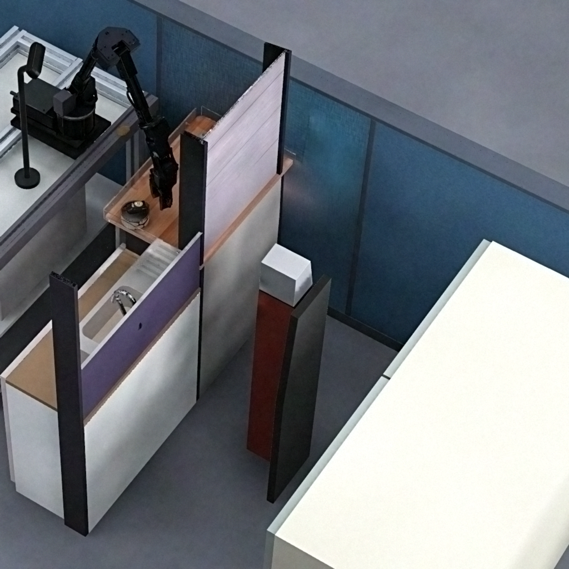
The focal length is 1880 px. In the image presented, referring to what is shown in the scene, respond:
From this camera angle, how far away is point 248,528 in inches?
175.11

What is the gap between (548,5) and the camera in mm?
5669

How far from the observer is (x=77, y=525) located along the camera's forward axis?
172.81 inches

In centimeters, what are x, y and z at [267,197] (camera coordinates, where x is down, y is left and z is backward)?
(-20.6, 4.0, -444.3)

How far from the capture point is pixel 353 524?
3.629 m

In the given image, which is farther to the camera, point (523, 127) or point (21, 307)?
point (523, 127)

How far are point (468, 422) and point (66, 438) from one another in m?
0.915

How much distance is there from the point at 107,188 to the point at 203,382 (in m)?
0.586

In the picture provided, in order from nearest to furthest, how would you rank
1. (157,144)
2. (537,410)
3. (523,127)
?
(537,410) → (157,144) → (523,127)

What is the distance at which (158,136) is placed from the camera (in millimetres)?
4178

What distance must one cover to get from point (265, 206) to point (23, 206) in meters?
0.572

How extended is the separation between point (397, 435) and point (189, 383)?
3.012 feet

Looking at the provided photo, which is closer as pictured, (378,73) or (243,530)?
(243,530)

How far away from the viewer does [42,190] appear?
14.322ft

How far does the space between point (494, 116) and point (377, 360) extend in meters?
0.956

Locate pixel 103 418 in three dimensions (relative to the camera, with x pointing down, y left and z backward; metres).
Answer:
(0.297, 0.401, -4.152)

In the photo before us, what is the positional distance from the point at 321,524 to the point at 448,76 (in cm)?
215.5

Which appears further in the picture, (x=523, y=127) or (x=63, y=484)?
(x=523, y=127)

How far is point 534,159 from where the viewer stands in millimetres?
5262

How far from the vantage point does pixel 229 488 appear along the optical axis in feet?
14.818

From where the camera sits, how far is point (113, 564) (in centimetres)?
436.5

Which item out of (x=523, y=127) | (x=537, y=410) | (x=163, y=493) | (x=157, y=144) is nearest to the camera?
(x=537, y=410)

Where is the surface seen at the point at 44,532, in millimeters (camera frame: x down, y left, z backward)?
(583, 563, -4409)
